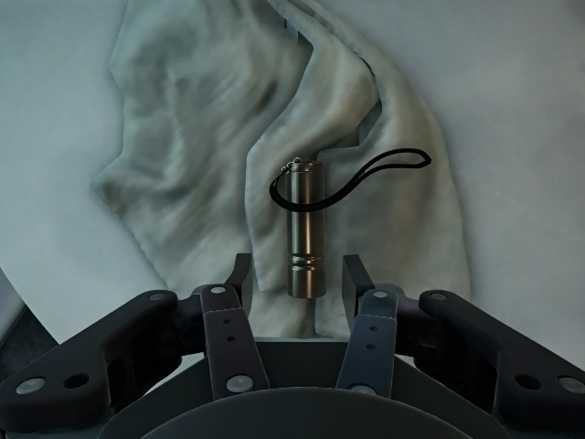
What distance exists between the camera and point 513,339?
11.1cm

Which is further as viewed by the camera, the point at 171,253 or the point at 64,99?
the point at 64,99

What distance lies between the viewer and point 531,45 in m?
0.34

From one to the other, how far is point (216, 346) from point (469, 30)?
34.0cm

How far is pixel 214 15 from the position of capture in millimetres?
304

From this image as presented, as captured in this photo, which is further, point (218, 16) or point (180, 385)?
point (218, 16)

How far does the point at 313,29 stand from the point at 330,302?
0.19 m

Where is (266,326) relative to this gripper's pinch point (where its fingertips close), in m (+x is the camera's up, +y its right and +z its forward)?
(-0.051, -0.021, 0.107)

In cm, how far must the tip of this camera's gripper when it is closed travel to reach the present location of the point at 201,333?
6.2

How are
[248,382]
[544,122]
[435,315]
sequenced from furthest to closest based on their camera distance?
[544,122] > [435,315] > [248,382]

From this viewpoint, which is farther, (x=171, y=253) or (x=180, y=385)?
(x=171, y=253)

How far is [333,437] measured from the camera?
4.7 cm

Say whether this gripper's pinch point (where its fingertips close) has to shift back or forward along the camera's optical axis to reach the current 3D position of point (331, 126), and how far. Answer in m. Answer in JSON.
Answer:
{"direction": "forward", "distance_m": 0.089}

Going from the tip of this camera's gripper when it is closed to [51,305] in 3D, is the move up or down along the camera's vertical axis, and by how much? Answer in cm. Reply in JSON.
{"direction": "down", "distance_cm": 3.9}

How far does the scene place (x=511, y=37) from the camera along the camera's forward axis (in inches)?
13.21

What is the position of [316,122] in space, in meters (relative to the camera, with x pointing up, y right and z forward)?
(0.065, 0.016, 0.277)

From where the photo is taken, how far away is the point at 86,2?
33.9 cm

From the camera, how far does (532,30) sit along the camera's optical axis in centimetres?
33.6

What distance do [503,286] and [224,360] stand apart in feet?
0.92

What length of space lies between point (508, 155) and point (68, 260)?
0.35 m

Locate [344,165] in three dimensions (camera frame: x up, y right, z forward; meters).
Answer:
(0.038, 0.036, 0.286)

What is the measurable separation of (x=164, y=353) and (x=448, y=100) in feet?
0.95

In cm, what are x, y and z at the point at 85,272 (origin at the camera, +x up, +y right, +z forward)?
(-4.0, -15.7, 31.4)

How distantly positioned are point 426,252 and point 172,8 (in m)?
0.26

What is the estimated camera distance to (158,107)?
0.30m

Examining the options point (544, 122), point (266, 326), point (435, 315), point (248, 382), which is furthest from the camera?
point (544, 122)

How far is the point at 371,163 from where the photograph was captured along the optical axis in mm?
263
